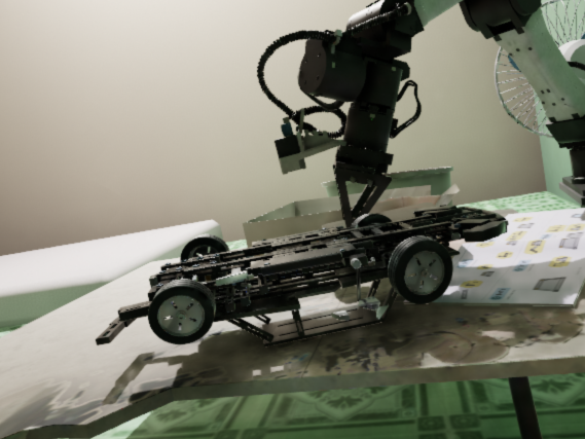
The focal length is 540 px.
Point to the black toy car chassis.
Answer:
(372,247)

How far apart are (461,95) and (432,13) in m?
1.899

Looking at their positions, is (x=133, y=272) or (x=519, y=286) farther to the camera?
(x=133, y=272)

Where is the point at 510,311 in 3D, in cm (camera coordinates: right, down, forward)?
(18.6, 7.8, 46.0)

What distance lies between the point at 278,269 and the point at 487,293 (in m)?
0.207

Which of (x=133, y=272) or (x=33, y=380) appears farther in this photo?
(x=133, y=272)

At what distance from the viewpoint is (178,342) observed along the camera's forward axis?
436mm

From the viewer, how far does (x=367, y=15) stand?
25.78 inches

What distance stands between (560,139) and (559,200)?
1.388 m

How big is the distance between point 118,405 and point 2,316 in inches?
64.80

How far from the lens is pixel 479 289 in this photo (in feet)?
1.706

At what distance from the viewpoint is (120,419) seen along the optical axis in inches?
16.28

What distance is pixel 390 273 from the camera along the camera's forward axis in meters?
0.438

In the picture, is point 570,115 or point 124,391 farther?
point 570,115

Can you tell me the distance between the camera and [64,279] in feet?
5.835

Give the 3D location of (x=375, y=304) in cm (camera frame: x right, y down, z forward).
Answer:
(6.4, 6.6, 41.6)

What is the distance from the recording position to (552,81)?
84.3cm

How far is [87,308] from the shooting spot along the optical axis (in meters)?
0.785
